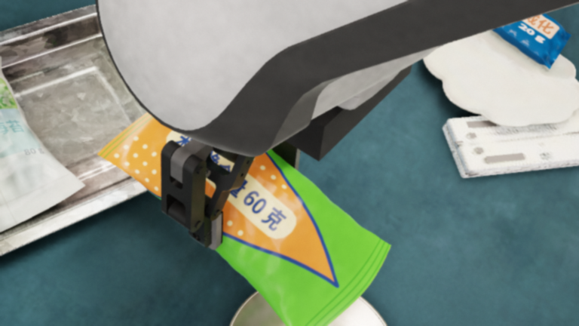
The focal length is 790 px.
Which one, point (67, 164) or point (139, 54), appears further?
point (67, 164)

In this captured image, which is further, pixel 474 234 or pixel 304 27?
pixel 474 234

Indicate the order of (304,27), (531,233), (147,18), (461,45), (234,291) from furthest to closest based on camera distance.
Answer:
1. (461,45)
2. (531,233)
3. (234,291)
4. (147,18)
5. (304,27)

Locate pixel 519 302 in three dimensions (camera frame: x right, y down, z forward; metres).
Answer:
(0.195, 0.118, 0.673)

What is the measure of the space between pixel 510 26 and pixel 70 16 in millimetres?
430

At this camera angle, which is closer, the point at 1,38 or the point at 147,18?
the point at 147,18

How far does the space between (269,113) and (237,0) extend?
40 mm

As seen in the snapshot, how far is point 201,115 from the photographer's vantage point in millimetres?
259

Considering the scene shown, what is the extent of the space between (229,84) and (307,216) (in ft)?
0.990

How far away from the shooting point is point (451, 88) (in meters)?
0.755

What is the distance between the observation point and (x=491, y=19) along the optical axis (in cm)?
17.6

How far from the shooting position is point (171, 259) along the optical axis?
2.005 ft

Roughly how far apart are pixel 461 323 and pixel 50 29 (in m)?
0.422

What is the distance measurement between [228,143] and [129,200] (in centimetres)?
37.5

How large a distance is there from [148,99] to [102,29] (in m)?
0.034

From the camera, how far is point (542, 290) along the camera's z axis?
685 millimetres

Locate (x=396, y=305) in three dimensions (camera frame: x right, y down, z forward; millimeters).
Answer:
(86, 115, 641)

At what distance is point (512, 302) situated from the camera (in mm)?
671

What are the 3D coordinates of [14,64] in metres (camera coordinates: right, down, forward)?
(-0.230, -0.083, 0.666)

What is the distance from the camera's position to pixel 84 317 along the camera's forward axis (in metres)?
0.570

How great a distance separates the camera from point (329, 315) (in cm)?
52.8

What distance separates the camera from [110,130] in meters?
0.656

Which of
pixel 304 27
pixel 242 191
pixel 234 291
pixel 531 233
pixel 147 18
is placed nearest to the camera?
pixel 304 27
